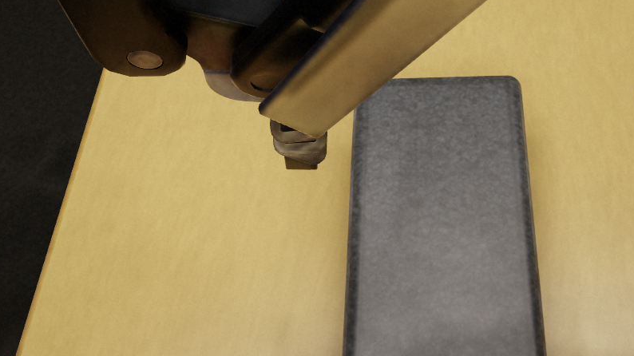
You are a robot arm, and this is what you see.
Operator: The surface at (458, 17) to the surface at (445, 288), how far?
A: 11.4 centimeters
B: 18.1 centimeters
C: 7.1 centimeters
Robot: A
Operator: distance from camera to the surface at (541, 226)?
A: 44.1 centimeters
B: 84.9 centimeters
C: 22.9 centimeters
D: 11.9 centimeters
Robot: C
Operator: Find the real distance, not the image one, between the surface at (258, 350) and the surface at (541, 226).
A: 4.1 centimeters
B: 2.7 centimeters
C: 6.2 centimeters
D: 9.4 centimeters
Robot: D
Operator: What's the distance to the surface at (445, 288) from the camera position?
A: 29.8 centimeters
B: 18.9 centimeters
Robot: B
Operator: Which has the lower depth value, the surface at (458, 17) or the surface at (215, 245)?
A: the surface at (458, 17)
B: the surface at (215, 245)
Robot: A
